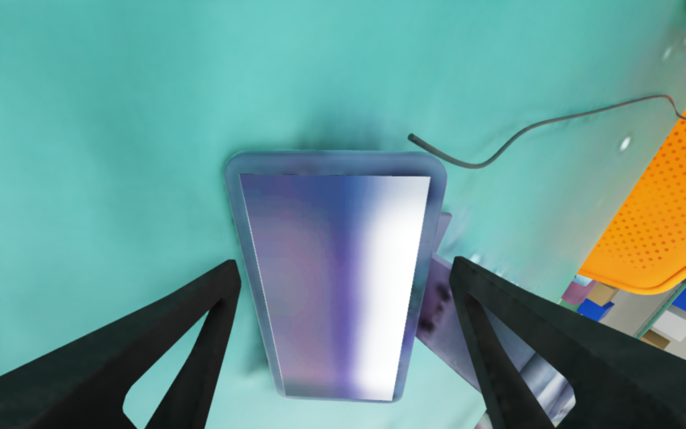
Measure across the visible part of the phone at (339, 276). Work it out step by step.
Physical size ≈ 8.1 cm
Edge pixels: (247, 275), (427, 277)
Size in the image = √((427 - 247)² + (277 - 275)²) = 180 px
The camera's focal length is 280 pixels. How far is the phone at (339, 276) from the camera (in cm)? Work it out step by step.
Depth = focal length × physical size / size in the image = 280 × 8.1 / 180 = 12.6 cm
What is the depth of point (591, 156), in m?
0.27
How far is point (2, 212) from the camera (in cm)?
8.3
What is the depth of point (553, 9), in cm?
15.7
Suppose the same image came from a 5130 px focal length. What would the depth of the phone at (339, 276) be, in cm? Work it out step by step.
Depth = focal length × physical size / size in the image = 5130 × 8.1 / 180 = 230.8 cm
